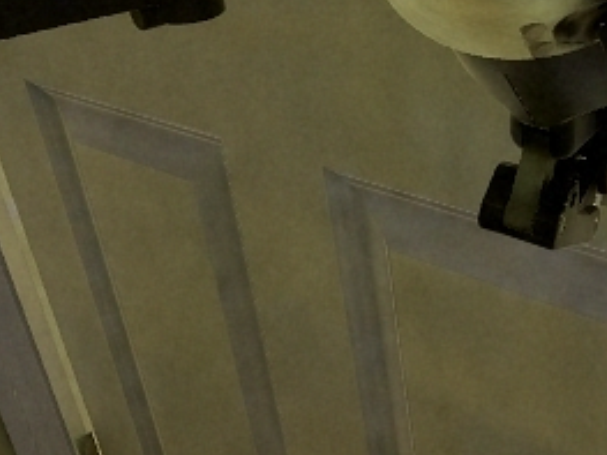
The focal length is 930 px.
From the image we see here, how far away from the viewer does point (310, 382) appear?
73.0 centimetres

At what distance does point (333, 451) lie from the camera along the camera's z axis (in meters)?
0.754

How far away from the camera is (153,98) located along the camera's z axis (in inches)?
27.65

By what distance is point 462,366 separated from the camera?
58.9 centimetres

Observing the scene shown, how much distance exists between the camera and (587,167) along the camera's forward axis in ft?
1.090

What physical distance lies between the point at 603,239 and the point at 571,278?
0.044 meters

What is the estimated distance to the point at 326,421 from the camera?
2.427 feet

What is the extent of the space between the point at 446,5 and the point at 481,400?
1.433ft

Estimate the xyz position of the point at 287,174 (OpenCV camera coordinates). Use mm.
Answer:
(-9, -36, 629)

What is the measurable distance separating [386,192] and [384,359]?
14.6cm

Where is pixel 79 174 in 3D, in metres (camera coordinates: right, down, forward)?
(-0.193, -0.047, 0.860)

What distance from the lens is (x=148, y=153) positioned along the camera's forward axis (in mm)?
753

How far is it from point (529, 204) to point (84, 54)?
1.737 ft

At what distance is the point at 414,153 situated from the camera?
0.533 meters

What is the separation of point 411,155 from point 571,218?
24.8cm

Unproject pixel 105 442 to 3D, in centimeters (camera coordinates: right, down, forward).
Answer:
(-21.7, 24.0, 110.0)

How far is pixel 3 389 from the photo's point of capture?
1081mm

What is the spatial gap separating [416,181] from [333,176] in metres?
0.075
